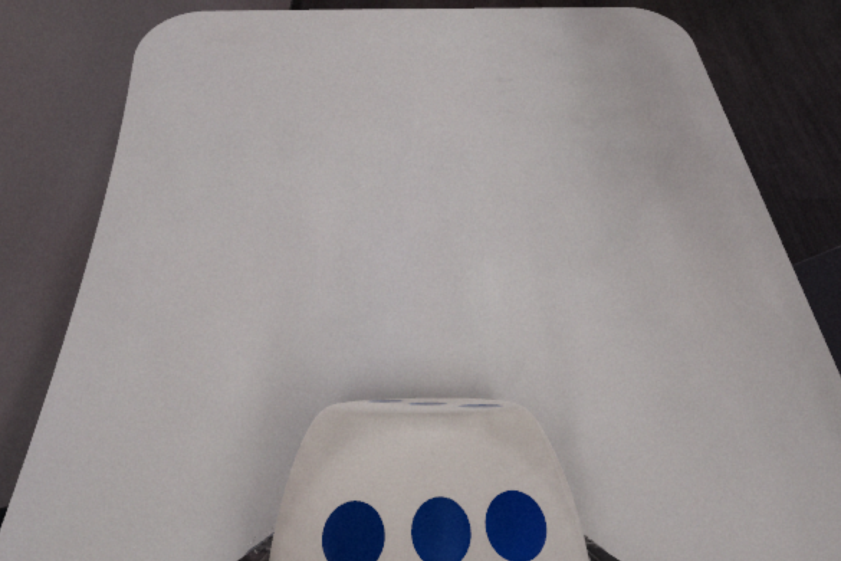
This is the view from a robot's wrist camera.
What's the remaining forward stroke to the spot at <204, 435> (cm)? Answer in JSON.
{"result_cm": 5.2}
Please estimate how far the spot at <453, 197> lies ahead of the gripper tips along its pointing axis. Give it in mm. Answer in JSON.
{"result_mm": 104}
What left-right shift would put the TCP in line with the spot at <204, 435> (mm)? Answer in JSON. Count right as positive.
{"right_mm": -114}
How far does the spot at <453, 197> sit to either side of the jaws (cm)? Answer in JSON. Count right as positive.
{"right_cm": 2.3}
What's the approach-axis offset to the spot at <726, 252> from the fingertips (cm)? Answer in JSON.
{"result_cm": 9.0}
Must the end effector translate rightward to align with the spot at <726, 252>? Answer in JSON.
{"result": true}
